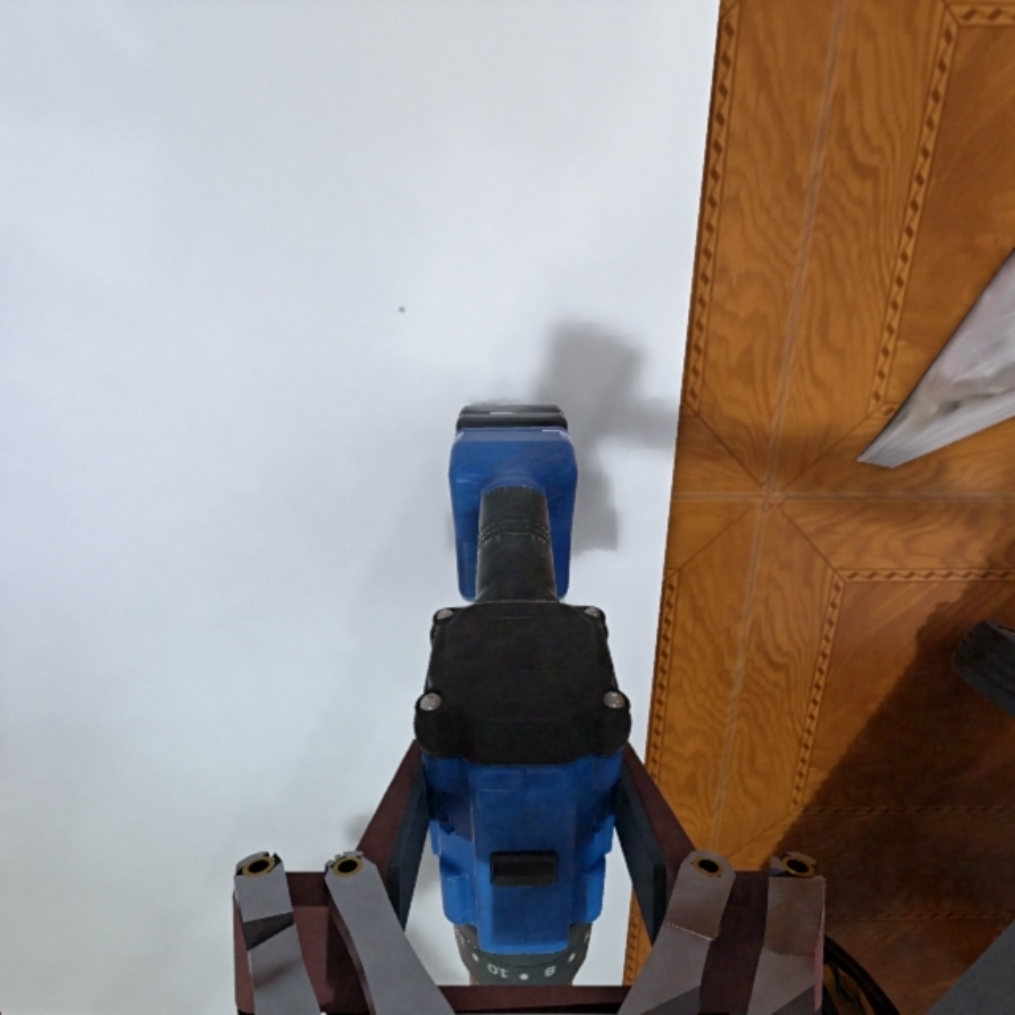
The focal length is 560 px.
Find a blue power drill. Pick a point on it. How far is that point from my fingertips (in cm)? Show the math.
Where the fingertips would meet: pixel (520, 764), depth: about 18.7 cm
Blue power drill: pixel (527, 723), depth: about 13.6 cm
Forward = object depth - fingertip depth = 13.6 - 18.7 = -5.1 cm
Right of the fingertips: about 0.1 cm
Down from the fingertips: about -3.4 cm
Straight-line distance = sqrt(forward^2 + right^2 + down^2) = sqrt((-5.1)^2 + 0.1^2 + (-3.4)^2) = 6.1 cm
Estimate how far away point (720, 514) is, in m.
0.465
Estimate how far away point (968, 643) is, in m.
0.446
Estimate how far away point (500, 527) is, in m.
0.253
